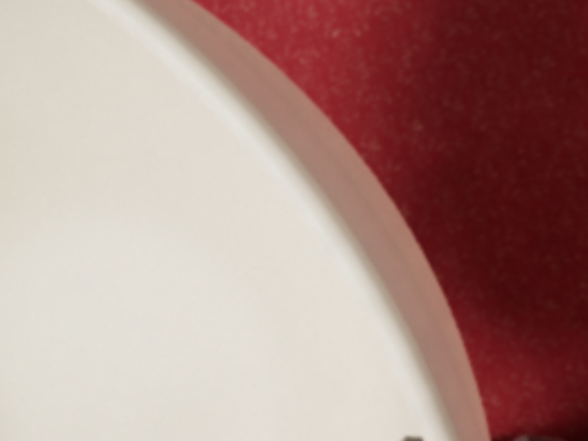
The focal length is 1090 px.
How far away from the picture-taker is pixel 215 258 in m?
0.16

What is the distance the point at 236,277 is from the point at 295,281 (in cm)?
1.2

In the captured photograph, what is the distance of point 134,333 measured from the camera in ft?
0.56

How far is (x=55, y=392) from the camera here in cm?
17.9

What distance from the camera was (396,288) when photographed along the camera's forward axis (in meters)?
0.08

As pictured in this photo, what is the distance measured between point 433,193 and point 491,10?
4.5cm

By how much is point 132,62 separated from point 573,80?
0.442ft

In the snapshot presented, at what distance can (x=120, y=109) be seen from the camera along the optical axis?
15.4cm

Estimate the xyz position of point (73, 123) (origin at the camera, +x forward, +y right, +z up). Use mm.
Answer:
(160, -31, 14)

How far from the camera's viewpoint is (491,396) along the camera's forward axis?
0.27m

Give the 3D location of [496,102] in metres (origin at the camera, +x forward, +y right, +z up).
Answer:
(0.254, 0.047, 0.028)

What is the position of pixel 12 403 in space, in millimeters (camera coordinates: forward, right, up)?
(182, -46, -30)

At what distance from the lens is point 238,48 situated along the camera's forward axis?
9.8cm

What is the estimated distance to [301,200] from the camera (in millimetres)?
82

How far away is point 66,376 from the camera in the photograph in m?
0.18
